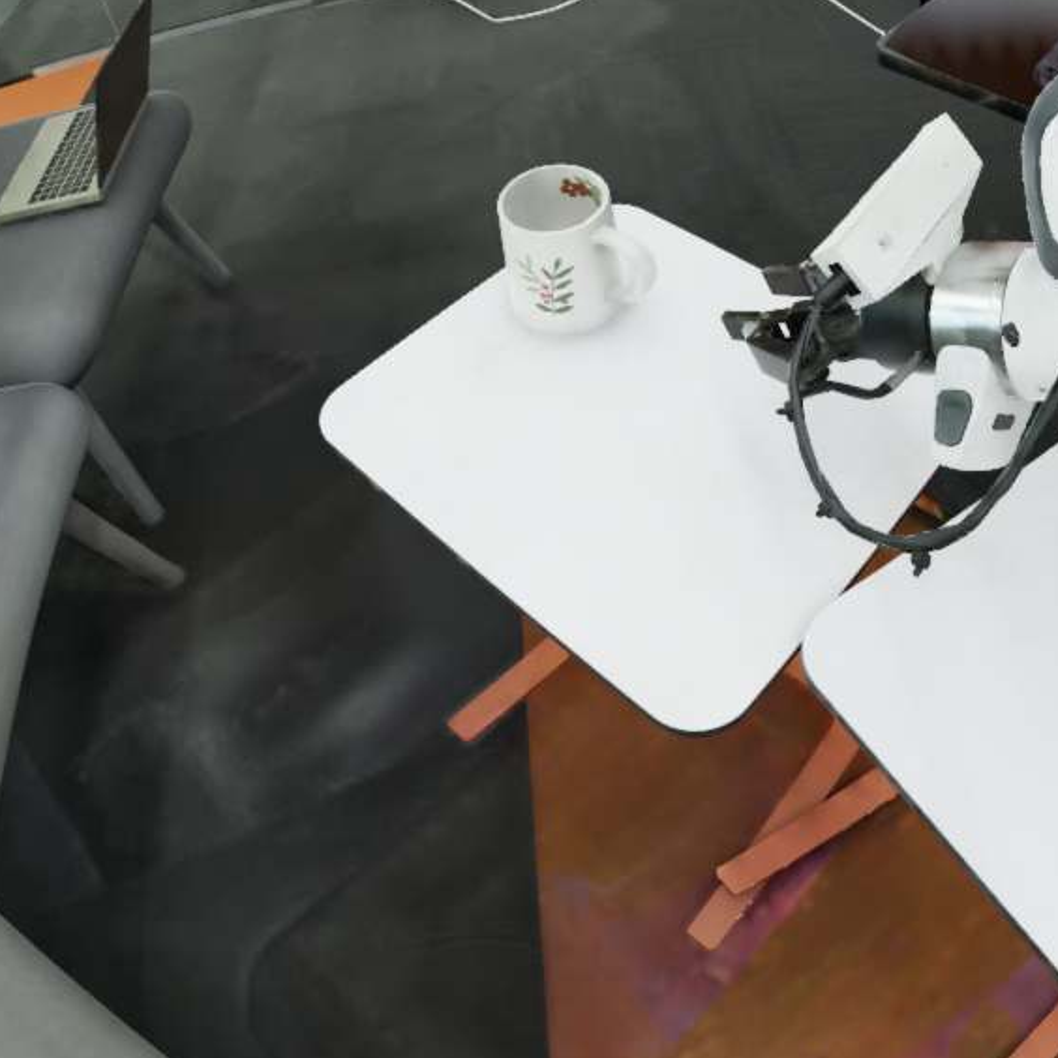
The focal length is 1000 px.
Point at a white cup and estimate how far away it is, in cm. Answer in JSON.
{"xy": [556, 248], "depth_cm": 74.0}
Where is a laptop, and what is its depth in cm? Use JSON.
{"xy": [59, 171], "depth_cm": 142.1}
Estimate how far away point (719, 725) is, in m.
0.579
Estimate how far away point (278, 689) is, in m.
1.327
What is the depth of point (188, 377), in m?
1.755
